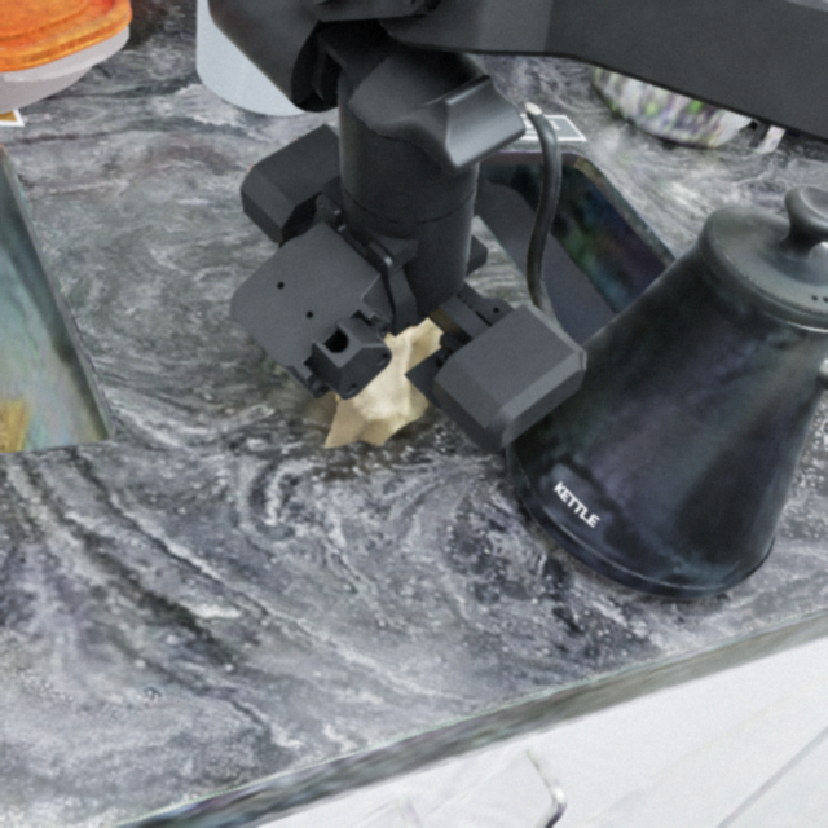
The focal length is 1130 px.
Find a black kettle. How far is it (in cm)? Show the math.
Position in the image: (664, 384)
Edges: (587, 568), (773, 317)
Apparent size = sqrt((773 - 587)^2 + (568 - 317)^2) = 312 px
True size ≈ 15.1 cm
Distance from the camera = focal length * true size / apparent size = 1130 * 15.1 / 312 = 54.7 cm
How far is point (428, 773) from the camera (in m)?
0.542
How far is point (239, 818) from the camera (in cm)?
44.7
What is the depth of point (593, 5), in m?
0.349
